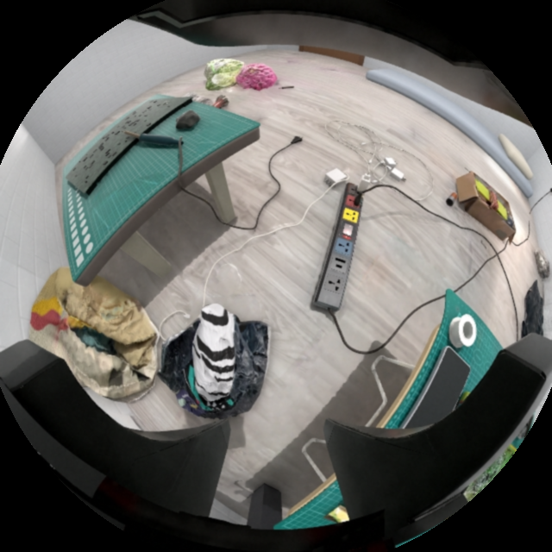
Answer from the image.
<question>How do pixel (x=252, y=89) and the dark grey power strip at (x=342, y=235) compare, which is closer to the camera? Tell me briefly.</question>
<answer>Closer: the dark grey power strip at (x=342, y=235)</answer>
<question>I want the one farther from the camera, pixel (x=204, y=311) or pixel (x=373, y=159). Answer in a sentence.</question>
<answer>The more distant is pixel (x=373, y=159).</answer>
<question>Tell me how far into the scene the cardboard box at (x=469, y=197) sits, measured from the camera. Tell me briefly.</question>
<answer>Depth: 53.0 centimeters.</answer>
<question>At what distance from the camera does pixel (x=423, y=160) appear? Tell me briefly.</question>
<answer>About 67.6 centimeters.</answer>
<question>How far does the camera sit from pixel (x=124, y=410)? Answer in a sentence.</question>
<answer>The depth is 35.9 centimeters.</answer>
